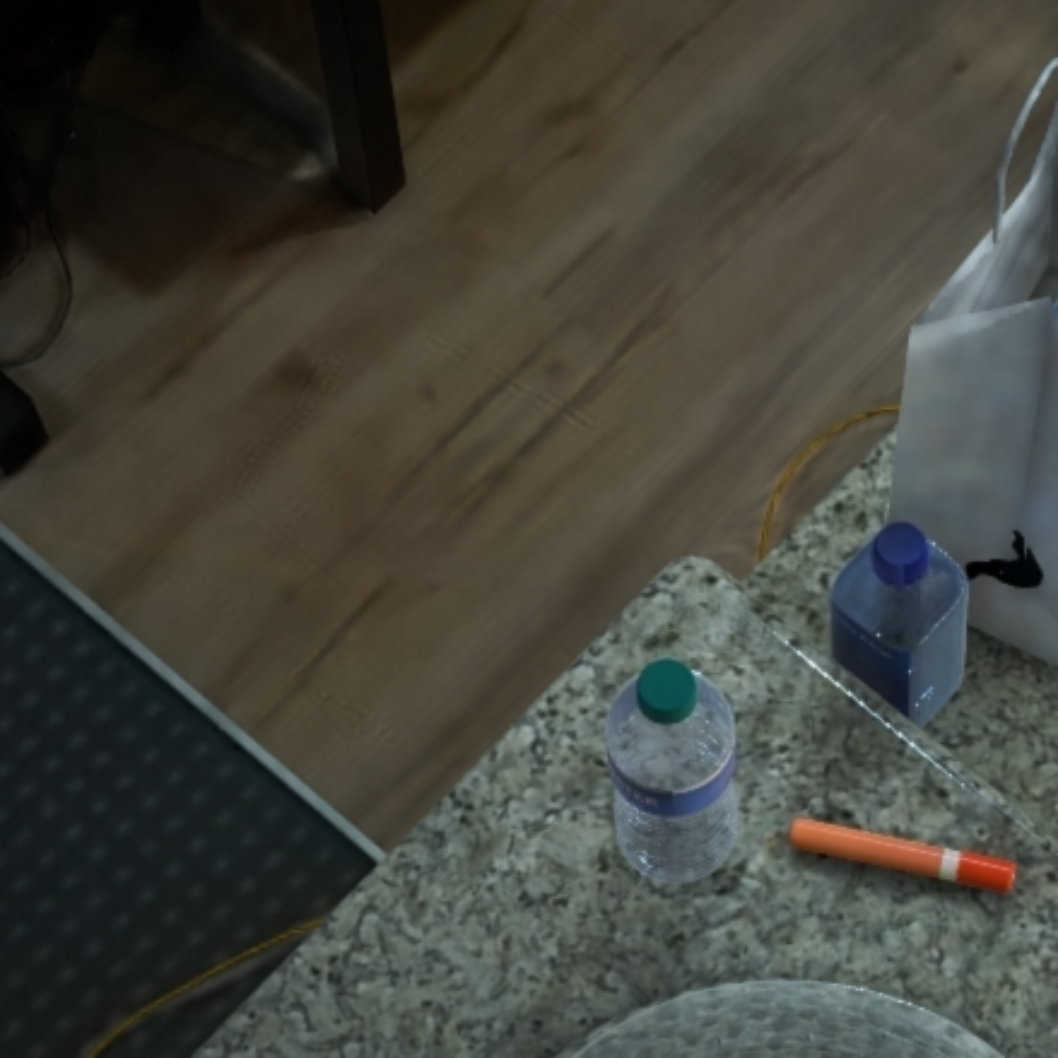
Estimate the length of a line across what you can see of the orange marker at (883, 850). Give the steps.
Real size ≈ 8.9 cm
Endpoints: (790, 831), (958, 866)
Size in the image = √((958 − 790)² + (866 − 831)²) = 172 px
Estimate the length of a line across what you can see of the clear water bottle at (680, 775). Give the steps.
Real size ≈ 6.0 cm
Endpoints: (612, 778), (732, 774)
Size in the image = √((732 − 612)² + (778 − 774)²) = 120 px
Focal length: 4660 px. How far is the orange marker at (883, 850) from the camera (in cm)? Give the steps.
Depth = focal length × real size / size in the image = 4660 × 8.9 / 172 = 241.1 cm
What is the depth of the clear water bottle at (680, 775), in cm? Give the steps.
Depth = focal length × real size / size in the image = 4660 × 6.0 / 120 = 233.0 cm
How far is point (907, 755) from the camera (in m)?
2.465
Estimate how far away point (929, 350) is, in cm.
235.3
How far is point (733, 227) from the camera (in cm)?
371.4
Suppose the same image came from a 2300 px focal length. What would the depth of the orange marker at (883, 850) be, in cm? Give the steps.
Depth = focal length × real size / size in the image = 2300 × 8.9 / 172 = 119.0 cm
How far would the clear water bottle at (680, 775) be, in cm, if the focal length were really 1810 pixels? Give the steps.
Depth = focal length × real size / size in the image = 1810 × 6.0 / 120 = 90.5 cm
